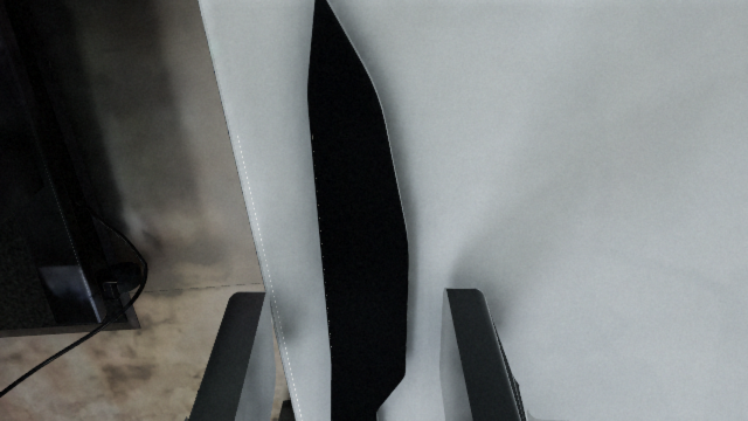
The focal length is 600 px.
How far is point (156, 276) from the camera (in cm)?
115.5
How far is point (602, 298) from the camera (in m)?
0.106
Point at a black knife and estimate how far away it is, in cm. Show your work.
Location: (354, 124)
Opposite edges: (316, 212), (401, 206)
Apparent size = √((401 - 316)² + (212 - 206)²) = 85 px
Real size ≈ 1.3 cm
Depth = focal length · real size / apparent size = 600 · 1.3 / 85 = 9.2 cm
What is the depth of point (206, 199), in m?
1.075
